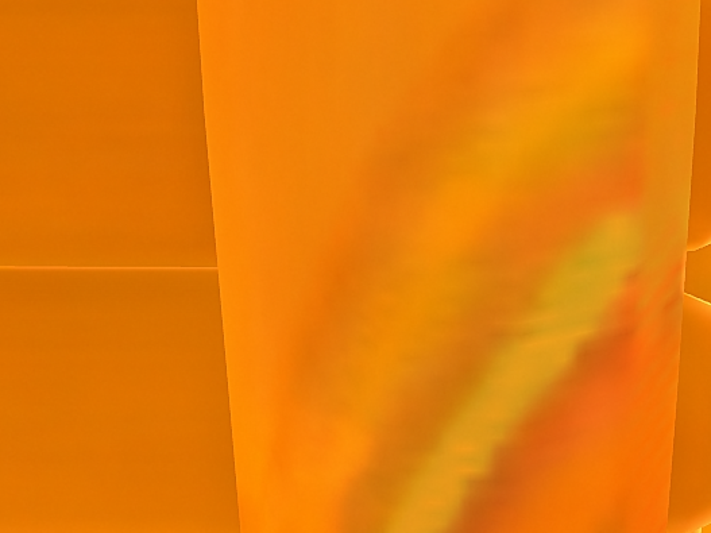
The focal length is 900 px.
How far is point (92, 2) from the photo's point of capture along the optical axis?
12.7 cm

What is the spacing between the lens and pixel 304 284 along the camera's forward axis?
0.08 m

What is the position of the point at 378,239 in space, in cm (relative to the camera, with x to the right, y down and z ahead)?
(0.2, -0.2, 7.5)

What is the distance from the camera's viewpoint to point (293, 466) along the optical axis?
8.8cm

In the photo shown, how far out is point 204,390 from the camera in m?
0.14

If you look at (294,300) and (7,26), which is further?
(7,26)

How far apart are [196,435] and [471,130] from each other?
0.09 m

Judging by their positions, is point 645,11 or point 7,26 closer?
point 645,11

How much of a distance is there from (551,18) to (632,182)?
0.02m

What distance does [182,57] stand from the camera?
0.12 metres

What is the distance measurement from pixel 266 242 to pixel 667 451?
48mm

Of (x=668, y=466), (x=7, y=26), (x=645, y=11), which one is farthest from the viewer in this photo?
(x=7, y=26)

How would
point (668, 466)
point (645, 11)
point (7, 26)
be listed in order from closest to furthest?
point (645, 11)
point (668, 466)
point (7, 26)

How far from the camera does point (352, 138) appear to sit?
0.240 feet

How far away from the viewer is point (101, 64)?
12.4cm

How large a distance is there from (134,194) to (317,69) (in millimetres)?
63

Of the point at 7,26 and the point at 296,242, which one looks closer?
the point at 296,242

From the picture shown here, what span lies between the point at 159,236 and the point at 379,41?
0.241ft

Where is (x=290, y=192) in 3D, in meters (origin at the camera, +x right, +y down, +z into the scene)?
(-0.006, -0.006, 0.078)

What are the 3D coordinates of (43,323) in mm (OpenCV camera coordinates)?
(-50, 9, 150)

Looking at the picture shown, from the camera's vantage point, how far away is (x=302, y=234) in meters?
0.08

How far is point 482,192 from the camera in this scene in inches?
2.87

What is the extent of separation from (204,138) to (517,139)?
63mm
